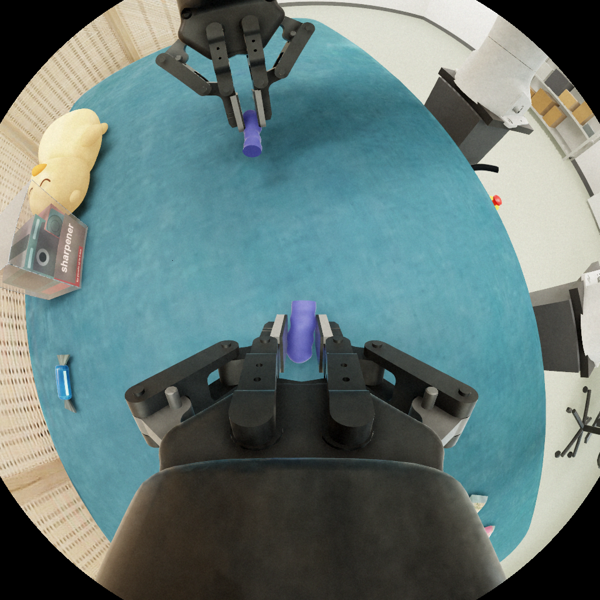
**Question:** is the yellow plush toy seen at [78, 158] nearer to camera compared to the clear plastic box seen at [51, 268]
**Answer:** no

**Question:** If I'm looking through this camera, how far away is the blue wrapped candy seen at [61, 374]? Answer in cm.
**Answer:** about 17.3 centimetres

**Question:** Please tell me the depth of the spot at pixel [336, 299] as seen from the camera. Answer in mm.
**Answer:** about 208 millimetres

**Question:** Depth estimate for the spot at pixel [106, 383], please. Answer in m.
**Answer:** about 0.190 metres

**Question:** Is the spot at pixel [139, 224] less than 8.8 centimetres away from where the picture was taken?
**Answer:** no

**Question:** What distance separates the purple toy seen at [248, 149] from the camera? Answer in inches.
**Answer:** about 6.7 inches

